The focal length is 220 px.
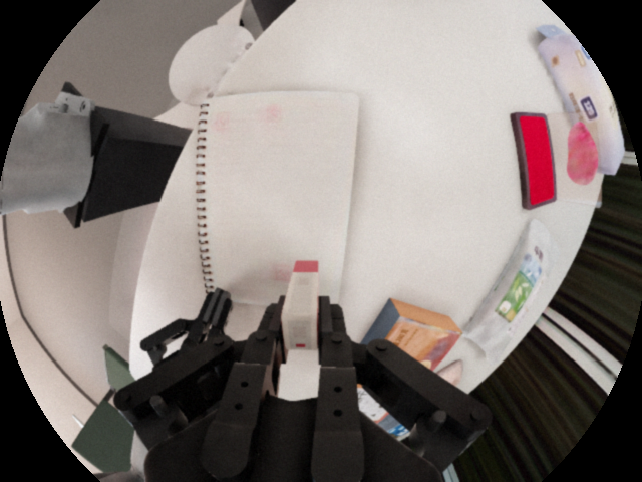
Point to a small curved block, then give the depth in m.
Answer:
(296, 307), 0.097 m

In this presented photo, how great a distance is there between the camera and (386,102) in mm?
178

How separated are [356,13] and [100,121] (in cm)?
32.7

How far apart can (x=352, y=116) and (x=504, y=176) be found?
0.19m

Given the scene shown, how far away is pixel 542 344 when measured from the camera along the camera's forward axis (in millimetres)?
280

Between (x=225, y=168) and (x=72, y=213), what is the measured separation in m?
0.29

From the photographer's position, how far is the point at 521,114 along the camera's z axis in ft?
0.53

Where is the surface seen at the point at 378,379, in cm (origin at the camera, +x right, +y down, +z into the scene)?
(2.4, 5.8, 8.1)

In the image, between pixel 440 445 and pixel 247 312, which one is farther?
pixel 247 312

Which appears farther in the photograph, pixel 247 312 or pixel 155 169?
pixel 155 169

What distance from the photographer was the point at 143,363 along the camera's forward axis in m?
0.28

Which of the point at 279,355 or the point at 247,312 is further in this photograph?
the point at 247,312

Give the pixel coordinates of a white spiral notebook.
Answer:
(268, 190)

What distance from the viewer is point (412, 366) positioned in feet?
0.23

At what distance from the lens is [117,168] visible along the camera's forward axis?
0.23 metres

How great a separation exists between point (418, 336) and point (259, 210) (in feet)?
0.67

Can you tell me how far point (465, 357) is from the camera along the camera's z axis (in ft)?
0.90

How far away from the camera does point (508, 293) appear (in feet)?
0.67

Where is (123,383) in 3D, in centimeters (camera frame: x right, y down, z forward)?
(-107.9, 77.7, 71.1)
